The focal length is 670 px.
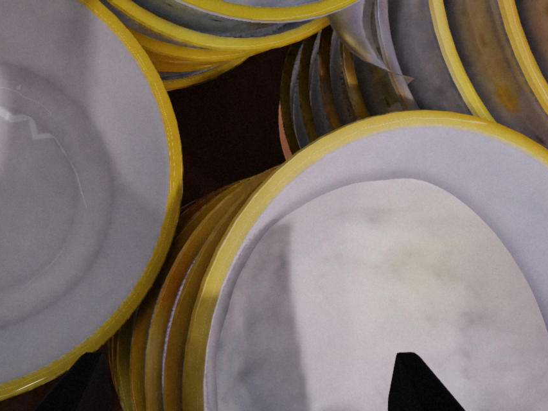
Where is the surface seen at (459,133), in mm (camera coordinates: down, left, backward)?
(-17, -43, -158)

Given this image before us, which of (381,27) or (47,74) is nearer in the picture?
(381,27)

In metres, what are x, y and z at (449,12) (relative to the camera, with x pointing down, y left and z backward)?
(-0.051, -0.047, -0.180)

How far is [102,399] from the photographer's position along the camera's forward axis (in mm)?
107

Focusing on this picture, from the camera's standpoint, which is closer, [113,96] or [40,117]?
[113,96]

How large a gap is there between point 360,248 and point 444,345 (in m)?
0.042

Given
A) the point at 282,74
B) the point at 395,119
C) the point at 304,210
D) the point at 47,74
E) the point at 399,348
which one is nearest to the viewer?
the point at 395,119

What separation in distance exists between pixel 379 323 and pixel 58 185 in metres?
0.115

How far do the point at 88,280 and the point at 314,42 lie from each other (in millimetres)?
128

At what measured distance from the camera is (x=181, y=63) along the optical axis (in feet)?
0.768

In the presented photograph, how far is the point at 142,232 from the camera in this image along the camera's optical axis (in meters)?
0.191

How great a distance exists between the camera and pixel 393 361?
0.633 feet

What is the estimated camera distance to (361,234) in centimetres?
18.9

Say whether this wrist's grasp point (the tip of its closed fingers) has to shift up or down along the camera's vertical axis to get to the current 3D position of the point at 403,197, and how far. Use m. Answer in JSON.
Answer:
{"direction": "up", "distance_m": 0.031}

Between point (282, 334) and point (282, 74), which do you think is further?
point (282, 74)

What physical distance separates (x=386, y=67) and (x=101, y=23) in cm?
8.2

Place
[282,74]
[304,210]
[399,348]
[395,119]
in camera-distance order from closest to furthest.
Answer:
[395,119] → [304,210] → [399,348] → [282,74]

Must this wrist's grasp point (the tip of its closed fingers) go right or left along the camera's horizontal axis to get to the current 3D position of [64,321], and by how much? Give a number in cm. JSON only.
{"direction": "left", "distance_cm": 5.7}

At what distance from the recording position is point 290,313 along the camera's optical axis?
18.7 cm

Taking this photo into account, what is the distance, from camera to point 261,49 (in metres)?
0.202

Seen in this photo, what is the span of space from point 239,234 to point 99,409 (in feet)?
0.147

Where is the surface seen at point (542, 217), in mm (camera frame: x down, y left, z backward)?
(3, -70, -176)

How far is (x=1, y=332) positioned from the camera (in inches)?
7.91

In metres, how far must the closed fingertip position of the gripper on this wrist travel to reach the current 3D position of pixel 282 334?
0.075

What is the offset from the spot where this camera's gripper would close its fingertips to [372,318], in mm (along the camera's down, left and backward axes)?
(4, -32, -81)

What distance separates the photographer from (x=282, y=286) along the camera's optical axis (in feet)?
0.609
